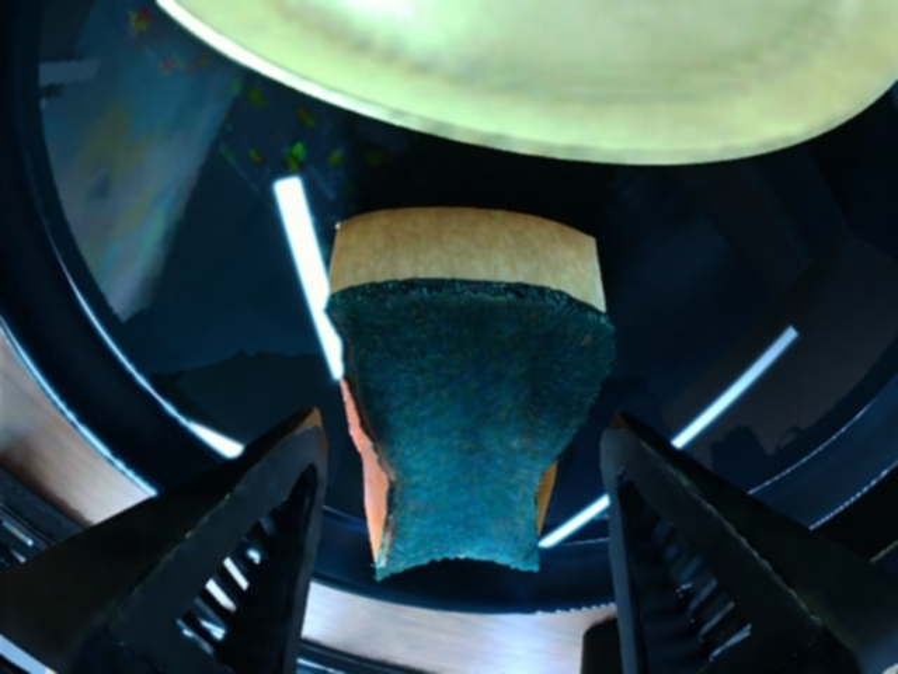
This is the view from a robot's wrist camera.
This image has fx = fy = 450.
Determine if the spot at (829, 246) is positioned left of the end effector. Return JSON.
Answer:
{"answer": false}
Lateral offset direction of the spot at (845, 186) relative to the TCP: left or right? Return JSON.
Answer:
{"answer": "right"}
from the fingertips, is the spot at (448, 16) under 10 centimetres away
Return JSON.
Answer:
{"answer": true}
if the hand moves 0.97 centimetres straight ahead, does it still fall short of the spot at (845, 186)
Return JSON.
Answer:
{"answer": true}
